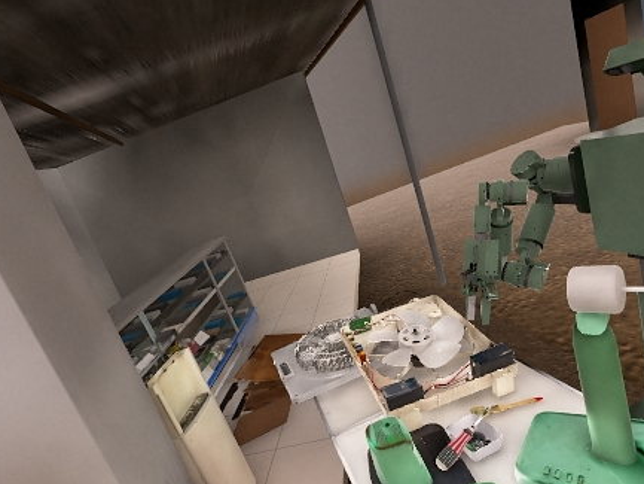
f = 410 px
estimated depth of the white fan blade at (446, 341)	1.17 m
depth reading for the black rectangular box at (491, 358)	1.08 m
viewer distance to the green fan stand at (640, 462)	0.74 m
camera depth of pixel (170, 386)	1.70 m
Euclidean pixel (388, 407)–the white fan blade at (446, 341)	0.27 m
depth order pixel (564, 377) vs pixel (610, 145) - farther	Pixel (564, 377)
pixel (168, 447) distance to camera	1.36 m
